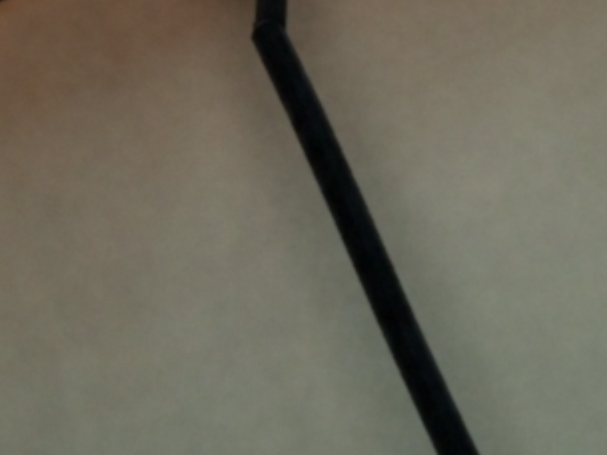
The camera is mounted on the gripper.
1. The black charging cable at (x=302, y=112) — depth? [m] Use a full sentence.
From the lens, the black charging cable at (x=302, y=112) is about 0.150m away.
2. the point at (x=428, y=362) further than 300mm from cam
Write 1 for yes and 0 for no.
0
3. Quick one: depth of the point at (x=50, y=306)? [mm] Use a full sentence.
Looking through the camera, the point at (x=50, y=306) is about 179mm away.
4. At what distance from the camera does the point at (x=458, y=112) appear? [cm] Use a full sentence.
The distance from the camera to the point at (x=458, y=112) is 18.3cm.
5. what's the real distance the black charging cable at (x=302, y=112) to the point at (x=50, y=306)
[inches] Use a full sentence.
The black charging cable at (x=302, y=112) and the point at (x=50, y=306) are 1.9in apart.
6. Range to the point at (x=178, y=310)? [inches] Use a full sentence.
Along the camera's viewing axis, the point at (x=178, y=310) is 7.0in out.
